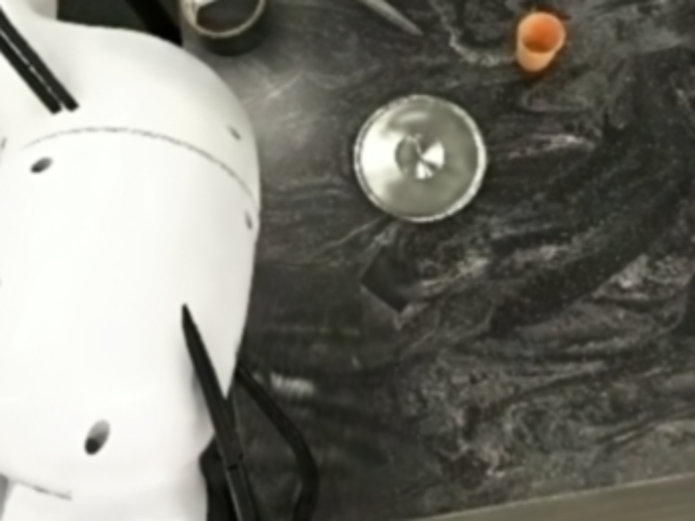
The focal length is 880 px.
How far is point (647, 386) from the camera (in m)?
0.74
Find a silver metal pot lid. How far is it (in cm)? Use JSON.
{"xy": [440, 163], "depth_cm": 81.3}
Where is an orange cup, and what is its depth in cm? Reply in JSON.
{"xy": [539, 27], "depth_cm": 81.6}
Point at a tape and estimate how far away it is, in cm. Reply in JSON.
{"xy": [244, 39], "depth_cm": 85.0}
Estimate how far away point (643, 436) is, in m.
0.73
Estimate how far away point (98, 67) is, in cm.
35.3
